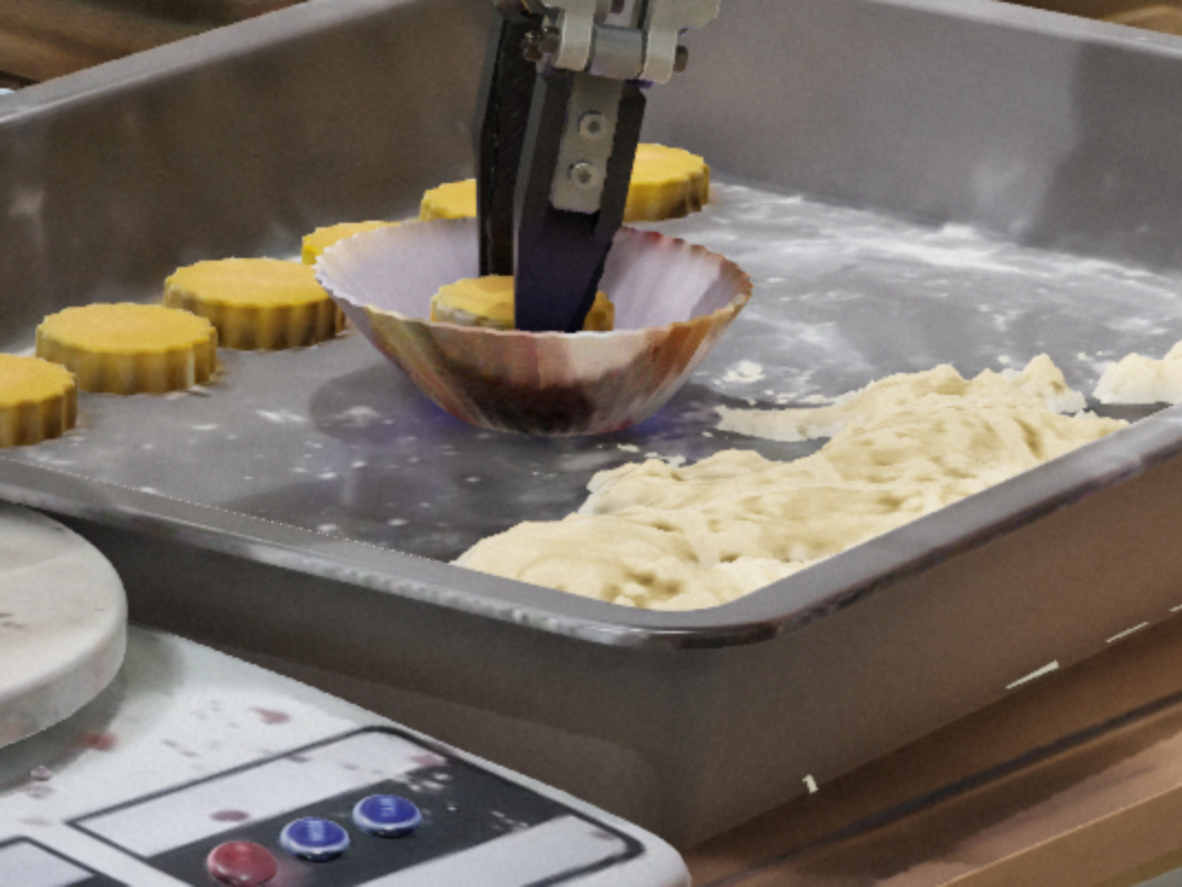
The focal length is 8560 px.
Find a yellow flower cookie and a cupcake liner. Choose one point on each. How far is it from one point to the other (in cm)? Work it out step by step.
Yellow flower cookie: at (131, 334), depth ≈ 171.2 cm
Cupcake liner: at (375, 268), depth ≈ 172.2 cm
Gap in the image plane ≈ 5.0 cm
Depth gap = 172.2 - 171.2 = 1.0 cm
Distance = √(gap in the image plane² + depth gap²) = √(5.0² + 1.0²) = 5.1 cm
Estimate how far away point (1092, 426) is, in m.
1.686
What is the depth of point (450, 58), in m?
1.861
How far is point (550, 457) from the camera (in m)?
1.680
